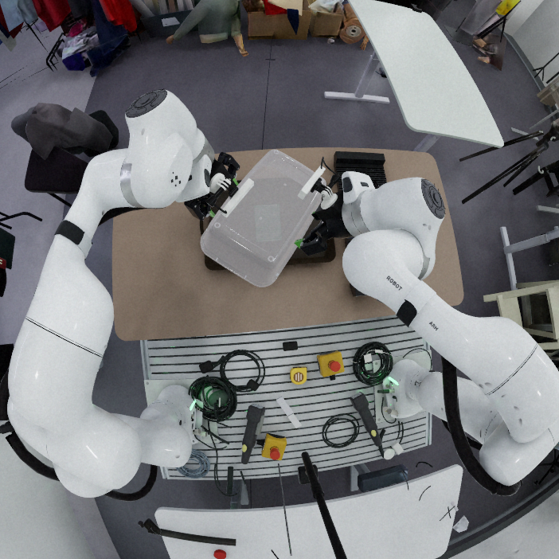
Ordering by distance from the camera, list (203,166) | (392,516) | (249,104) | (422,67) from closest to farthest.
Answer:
(203,166), (392,516), (422,67), (249,104)

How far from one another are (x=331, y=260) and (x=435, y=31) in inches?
66.30

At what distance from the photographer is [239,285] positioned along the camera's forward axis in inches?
33.88

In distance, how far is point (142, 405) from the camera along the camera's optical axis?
1611 mm

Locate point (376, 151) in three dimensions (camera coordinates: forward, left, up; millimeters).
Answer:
(952, -352, 470)

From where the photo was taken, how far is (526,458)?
0.26 metres

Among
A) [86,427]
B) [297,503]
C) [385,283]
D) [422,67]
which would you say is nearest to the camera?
[86,427]

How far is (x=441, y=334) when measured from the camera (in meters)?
0.33

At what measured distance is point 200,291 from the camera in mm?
851

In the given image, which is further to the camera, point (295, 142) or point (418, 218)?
point (295, 142)

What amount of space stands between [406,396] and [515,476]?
58.9 cm

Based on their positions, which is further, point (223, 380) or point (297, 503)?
point (297, 503)

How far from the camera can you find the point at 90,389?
0.876 ft

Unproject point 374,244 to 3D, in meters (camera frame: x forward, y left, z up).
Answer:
(0.380, -0.130, 0.049)

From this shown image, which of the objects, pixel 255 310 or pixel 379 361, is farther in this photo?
pixel 379 361

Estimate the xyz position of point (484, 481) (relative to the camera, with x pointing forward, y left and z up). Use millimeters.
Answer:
(295, -322, -317)

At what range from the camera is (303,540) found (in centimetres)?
79.1

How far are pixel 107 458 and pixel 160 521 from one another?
3.004 feet

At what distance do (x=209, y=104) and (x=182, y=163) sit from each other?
6.435ft

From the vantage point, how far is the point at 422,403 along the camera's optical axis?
0.61 metres

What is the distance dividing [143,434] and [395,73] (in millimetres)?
1616

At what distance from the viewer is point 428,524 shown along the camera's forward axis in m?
0.82

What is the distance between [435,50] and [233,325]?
68.57 inches
